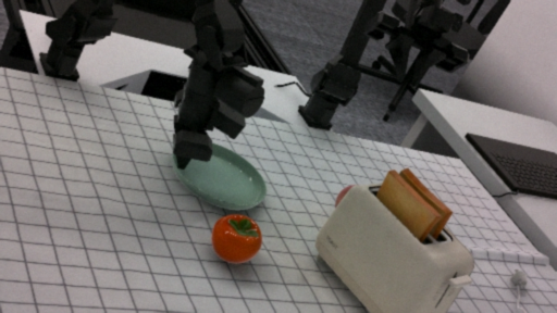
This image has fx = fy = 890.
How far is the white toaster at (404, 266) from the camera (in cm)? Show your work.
Real size ≈ 24.6 cm
Edges: (335, 208), (451, 306)
Size in the image = √((451 − 335)² + (306 − 208)²) = 152 px
Distance from the camera = focal length × real size / size in the image = 890 × 24.6 / 152 = 144.0 cm
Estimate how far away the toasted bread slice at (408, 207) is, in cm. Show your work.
Real size ≈ 11.2 cm
Edges: (383, 181), (430, 229)
Size in the image = √((430 − 383)² + (229 − 181)²) = 67 px
Distance from the camera = focal length × real size / size in the image = 890 × 11.2 / 67 = 148.8 cm
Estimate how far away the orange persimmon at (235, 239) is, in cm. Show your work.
Real size ≈ 8.0 cm
Edges: (211, 239), (262, 239)
Size in the image = 262 − 211 = 51 px
Distance from the camera = focal length × real size / size in the image = 890 × 8.0 / 51 = 139.6 cm
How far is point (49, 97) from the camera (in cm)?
155.5
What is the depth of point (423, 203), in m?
1.39
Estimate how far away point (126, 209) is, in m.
1.39
